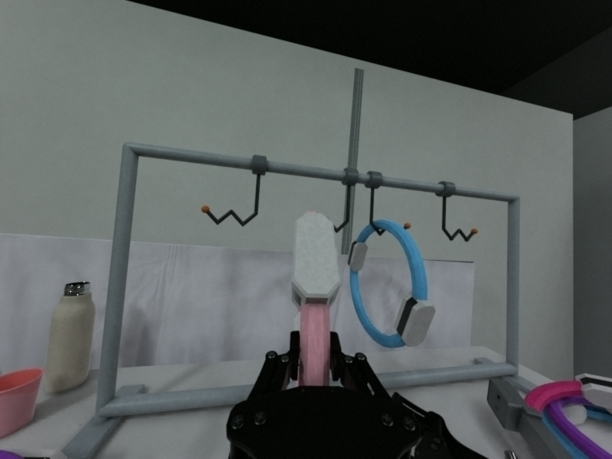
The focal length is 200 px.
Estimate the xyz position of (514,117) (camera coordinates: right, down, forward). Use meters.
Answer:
(1.223, -0.656, 1.182)

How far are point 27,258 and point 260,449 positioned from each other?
827 mm

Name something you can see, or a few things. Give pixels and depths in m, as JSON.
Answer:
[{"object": "light pink ring", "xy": [315, 278], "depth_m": 0.153}, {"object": "dark pink ring", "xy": [547, 394], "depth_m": 0.394}, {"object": "cream flask", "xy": [61, 345], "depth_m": 0.418}, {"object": "rack", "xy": [106, 405], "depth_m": 0.348}, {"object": "blue ring", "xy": [415, 312], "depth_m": 0.331}]

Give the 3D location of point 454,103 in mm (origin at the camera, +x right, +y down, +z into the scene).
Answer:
(813, -688, 1098)

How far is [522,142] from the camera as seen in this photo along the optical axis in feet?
3.901

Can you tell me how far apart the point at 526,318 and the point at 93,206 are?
2167 millimetres

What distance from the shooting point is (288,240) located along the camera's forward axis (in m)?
0.888

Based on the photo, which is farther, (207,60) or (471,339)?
(471,339)

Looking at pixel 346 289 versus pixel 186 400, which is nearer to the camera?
pixel 186 400

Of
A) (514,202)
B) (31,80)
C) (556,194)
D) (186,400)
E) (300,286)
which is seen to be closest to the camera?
(300,286)

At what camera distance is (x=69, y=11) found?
75.2 centimetres

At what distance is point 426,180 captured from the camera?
3.427ft

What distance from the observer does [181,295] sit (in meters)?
0.594

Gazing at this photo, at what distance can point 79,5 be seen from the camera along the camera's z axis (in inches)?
29.88

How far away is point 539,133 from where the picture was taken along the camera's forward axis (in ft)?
4.000

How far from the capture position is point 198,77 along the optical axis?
2.742ft

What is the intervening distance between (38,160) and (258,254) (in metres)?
0.870

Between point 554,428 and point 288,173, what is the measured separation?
2.295ft
